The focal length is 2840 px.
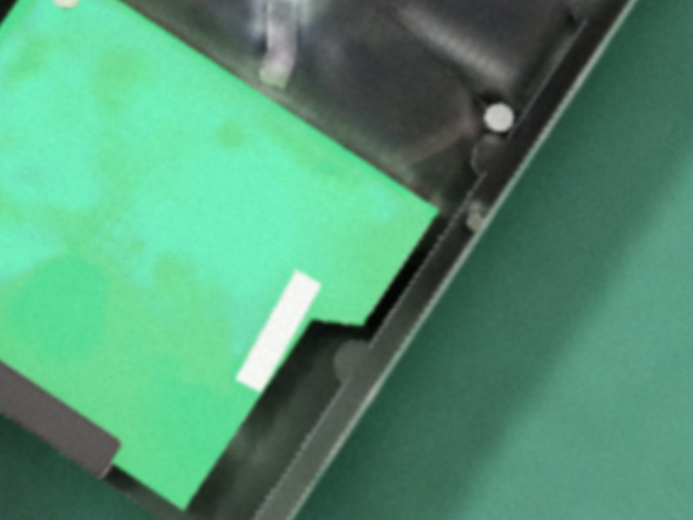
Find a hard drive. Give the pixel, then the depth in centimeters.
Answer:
(207,239), 50.2 centimeters

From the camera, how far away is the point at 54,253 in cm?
50.2

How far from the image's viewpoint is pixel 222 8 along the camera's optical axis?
0.51m

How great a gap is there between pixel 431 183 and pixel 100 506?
0.09 m

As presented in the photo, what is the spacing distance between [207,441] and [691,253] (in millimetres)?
99

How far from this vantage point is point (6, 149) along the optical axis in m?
0.50

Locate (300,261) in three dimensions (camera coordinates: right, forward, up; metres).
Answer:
(-0.008, 0.501, 0.000)

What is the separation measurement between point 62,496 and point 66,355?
0.03 metres

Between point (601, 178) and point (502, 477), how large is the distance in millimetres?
59

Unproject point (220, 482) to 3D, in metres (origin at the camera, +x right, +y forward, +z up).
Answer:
(-0.022, 0.500, -0.039)

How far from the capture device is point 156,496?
0.50 metres

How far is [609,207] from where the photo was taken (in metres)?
0.53

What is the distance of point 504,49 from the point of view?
50.8cm

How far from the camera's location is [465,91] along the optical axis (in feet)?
1.66

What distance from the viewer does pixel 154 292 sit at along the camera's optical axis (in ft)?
1.64
